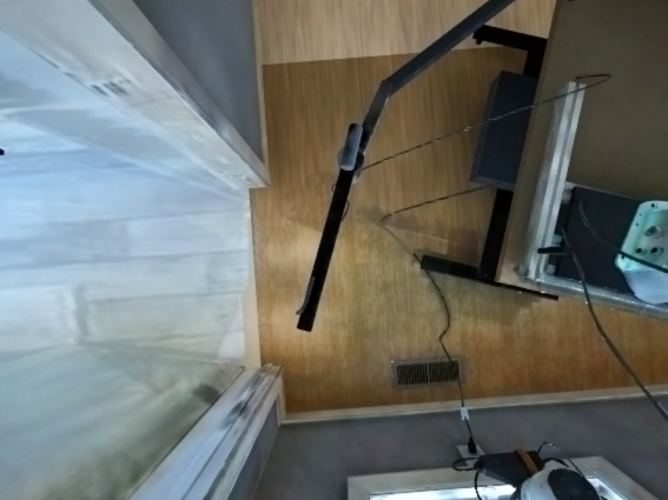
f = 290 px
<question>What is the depth value of the spot at (x=251, y=161)?
(A) 1.12 m (B) 0.66 m</question>
<answer>(A)</answer>
<question>What is the depth value of the spot at (x=447, y=222)?
(A) 2.67 m (B) 5.15 m (C) 1.39 m (D) 0.72 m</question>
<answer>(C)</answer>
<question>What is the depth value of the spot at (x=408, y=231)?
(A) 2.72 m (B) 1.39 m</question>
<answer>(B)</answer>
